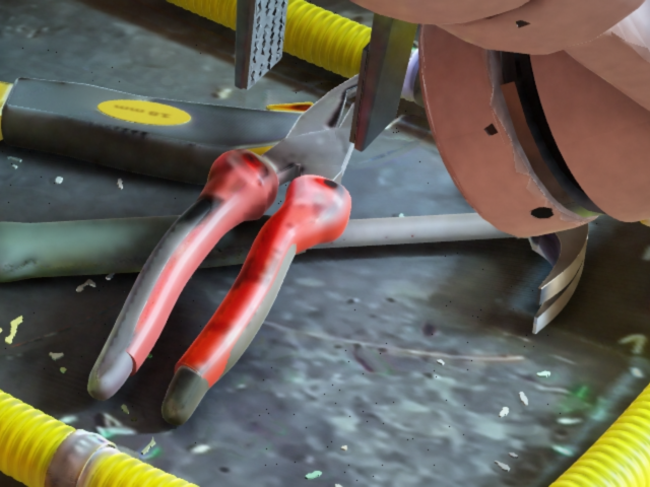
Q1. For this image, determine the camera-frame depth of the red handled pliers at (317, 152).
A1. 89.3 cm

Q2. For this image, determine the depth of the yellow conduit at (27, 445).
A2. 77.0 cm

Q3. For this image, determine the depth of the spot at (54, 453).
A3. 76.7 cm

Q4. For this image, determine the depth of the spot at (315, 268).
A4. 89.7 cm

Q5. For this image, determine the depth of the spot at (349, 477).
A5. 79.9 cm

